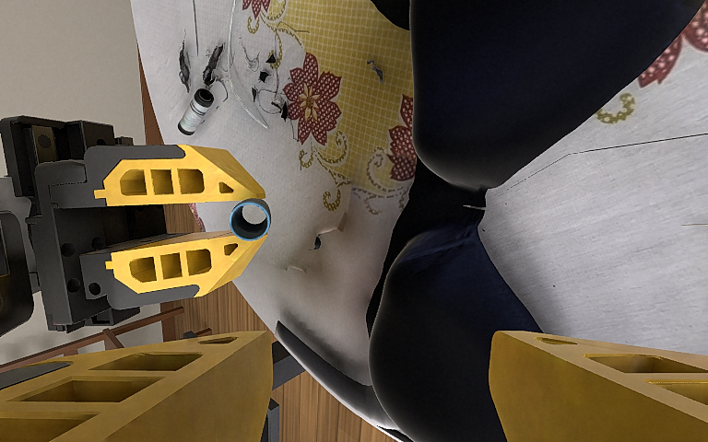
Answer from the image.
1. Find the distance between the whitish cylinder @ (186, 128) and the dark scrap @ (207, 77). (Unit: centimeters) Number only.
6.5
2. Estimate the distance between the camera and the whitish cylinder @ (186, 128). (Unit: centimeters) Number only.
41.8
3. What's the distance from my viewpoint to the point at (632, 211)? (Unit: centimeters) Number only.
17.3
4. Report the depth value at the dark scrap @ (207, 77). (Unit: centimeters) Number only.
38.8
